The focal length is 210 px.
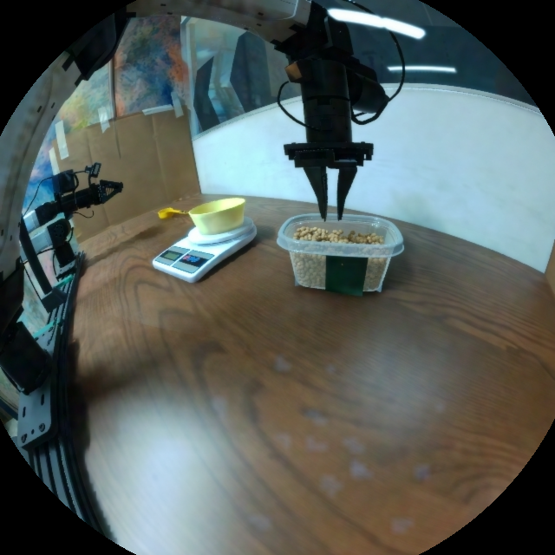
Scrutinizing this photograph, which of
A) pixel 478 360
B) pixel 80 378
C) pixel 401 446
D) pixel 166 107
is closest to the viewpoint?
pixel 401 446

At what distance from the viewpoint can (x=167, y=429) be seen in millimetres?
134

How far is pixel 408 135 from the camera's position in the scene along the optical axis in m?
0.372

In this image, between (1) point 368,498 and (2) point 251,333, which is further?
(2) point 251,333

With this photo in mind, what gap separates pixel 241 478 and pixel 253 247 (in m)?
0.376

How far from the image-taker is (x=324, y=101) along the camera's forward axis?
0.180 meters

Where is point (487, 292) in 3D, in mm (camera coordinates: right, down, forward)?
(332, 24, 222)

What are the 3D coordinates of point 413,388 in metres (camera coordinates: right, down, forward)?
(0.120, 0.098, 0.146)

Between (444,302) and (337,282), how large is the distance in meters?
0.156

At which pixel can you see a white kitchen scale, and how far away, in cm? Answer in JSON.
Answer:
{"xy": [199, 249], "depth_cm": 38.7}

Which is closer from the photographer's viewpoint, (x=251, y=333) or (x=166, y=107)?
(x=251, y=333)

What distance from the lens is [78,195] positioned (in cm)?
39.2

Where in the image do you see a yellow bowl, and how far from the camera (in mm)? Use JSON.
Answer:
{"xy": [219, 218], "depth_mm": 375}

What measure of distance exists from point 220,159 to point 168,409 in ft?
3.526

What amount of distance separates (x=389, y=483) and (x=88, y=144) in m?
1.444

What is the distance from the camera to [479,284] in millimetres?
241

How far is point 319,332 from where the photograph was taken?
0.722 feet

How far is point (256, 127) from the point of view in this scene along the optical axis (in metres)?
0.687

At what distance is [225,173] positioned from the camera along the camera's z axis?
3.158ft
